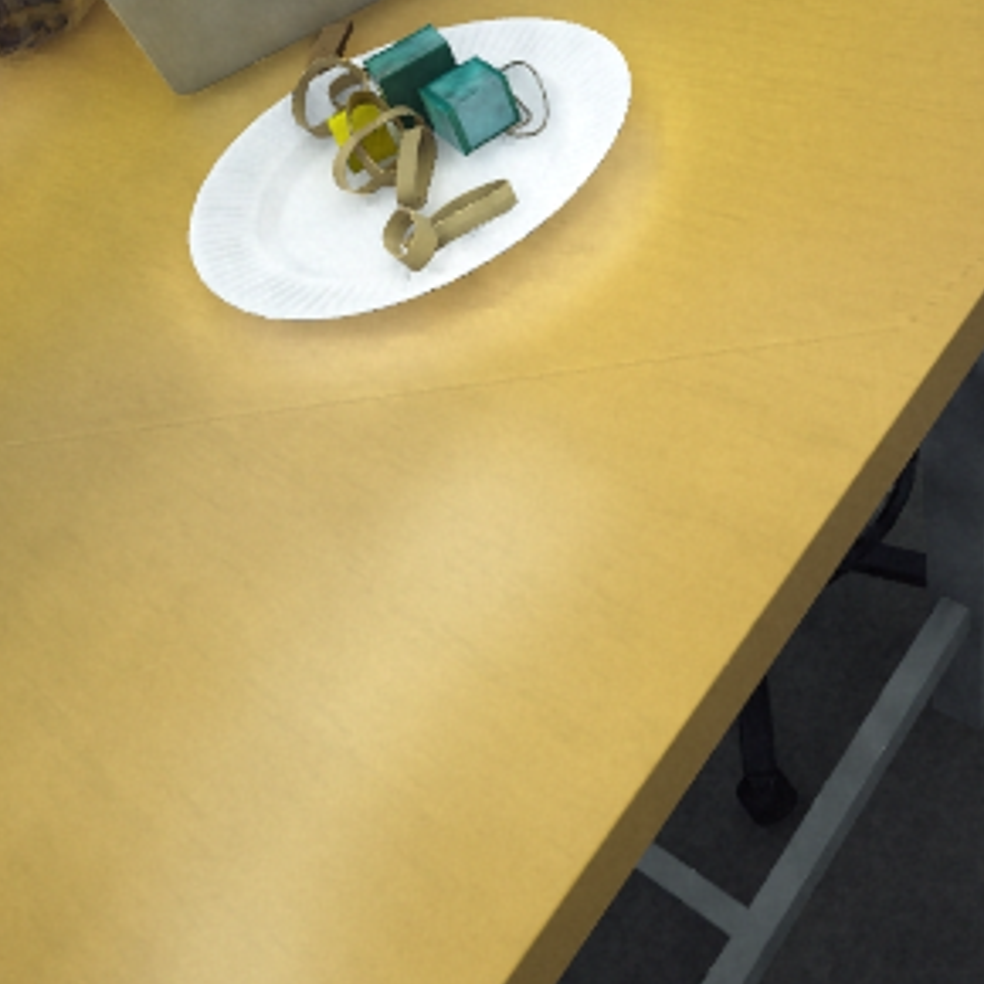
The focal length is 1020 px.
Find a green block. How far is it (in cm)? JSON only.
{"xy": [422, 55], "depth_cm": 49.3}
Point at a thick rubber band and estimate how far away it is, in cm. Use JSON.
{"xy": [490, 201], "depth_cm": 43.7}
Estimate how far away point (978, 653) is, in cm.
109.4
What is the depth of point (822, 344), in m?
0.355
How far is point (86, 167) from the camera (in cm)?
62.9
